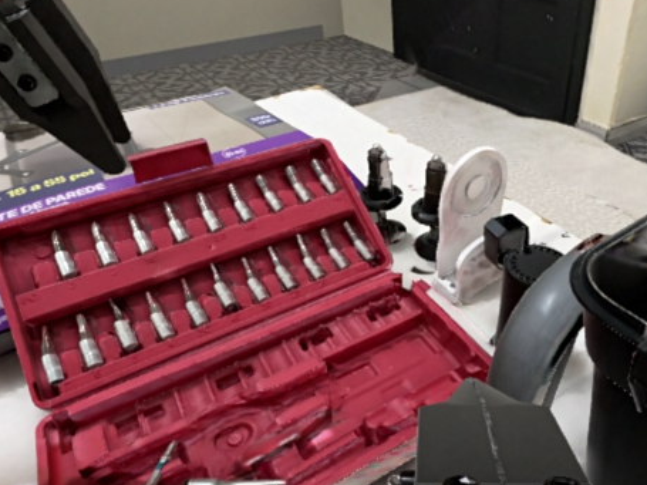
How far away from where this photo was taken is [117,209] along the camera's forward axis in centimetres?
41.0

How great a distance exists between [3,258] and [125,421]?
14.0 cm

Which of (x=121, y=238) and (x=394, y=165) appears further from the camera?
(x=394, y=165)

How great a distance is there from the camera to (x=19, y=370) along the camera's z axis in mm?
394

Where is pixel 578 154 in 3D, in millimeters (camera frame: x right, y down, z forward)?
(843, -291, 1615)

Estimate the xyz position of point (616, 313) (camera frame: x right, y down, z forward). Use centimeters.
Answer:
(9.6, 2.3, 15.9)

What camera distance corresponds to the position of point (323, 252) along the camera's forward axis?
41.2 cm

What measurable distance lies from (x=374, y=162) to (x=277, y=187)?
0.078 meters

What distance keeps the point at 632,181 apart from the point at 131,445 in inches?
61.08

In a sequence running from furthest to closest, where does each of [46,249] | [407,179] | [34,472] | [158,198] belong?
1. [407,179]
2. [158,198]
3. [46,249]
4. [34,472]

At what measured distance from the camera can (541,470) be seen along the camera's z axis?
72 millimetres

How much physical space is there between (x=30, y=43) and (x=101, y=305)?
22.4 centimetres

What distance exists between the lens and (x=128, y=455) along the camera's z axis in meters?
0.307

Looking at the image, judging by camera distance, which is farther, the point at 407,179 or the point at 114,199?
the point at 407,179

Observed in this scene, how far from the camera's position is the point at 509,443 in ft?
0.264

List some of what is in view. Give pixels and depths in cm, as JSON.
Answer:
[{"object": "white bracket", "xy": [467, 195], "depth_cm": 37.9}]

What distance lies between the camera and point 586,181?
1468mm

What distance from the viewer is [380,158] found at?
420mm
